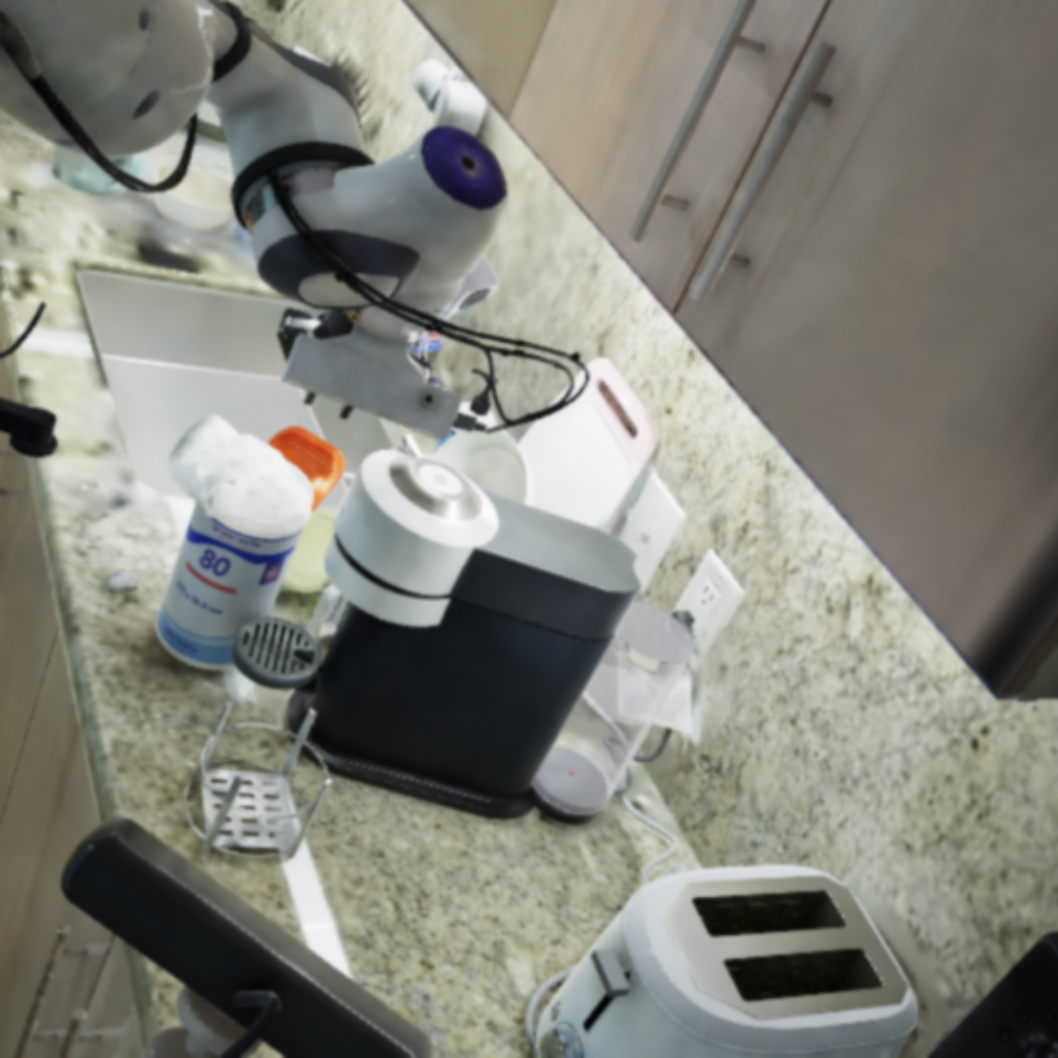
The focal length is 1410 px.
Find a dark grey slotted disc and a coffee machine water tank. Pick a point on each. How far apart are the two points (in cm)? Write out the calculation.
Dark grey slotted disc: pixel (278, 655), depth ≈ 139.5 cm
Coffee machine water tank: pixel (617, 695), depth ≈ 137.2 cm
Difference across the image ≈ 33.7 cm
Depth difference = 139.5 − 137.2 = 2.3 cm
Distance = √(difference across the image² + depth difference²) = √(33.7² + 2.3²) = 33.8 cm
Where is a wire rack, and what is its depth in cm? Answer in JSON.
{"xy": [282, 779], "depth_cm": 133.3}
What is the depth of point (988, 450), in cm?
84.3
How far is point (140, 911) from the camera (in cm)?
56.3
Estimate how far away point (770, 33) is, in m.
1.052
